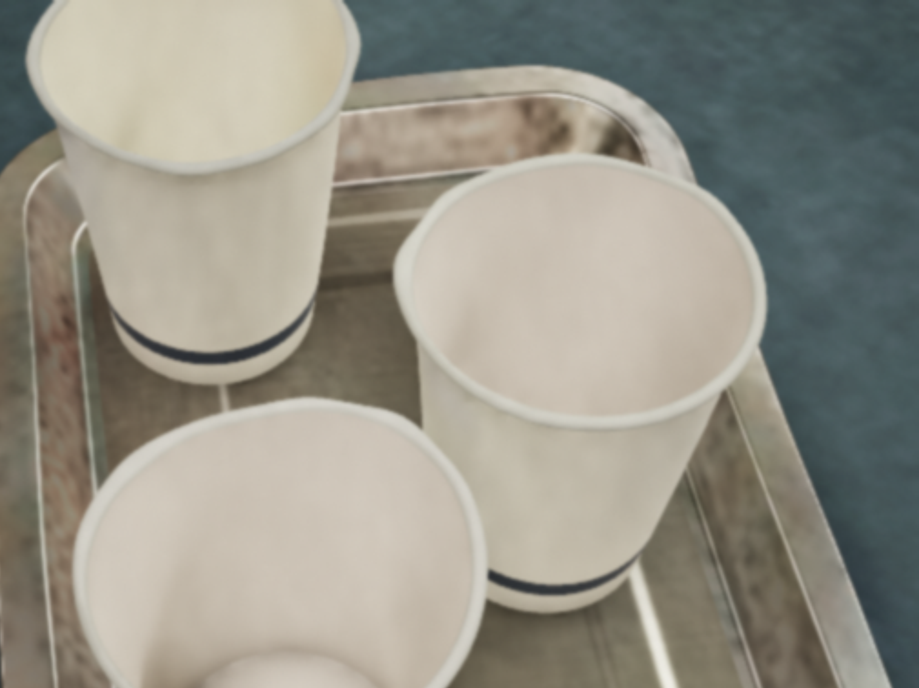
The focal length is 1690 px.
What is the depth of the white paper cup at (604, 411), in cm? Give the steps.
Real size ≈ 9.4 cm
Edge pixels: (553, 154), (635, 563)
Size in pixels = √((635 - 553)² + (563 - 154)²) = 417 px
Distance from the camera = focal length · real size / size in pixels = 1690 · 9.4 / 417 = 38.1 cm
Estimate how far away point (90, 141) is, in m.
0.362
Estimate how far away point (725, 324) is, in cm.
36.0
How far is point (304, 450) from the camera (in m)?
0.332
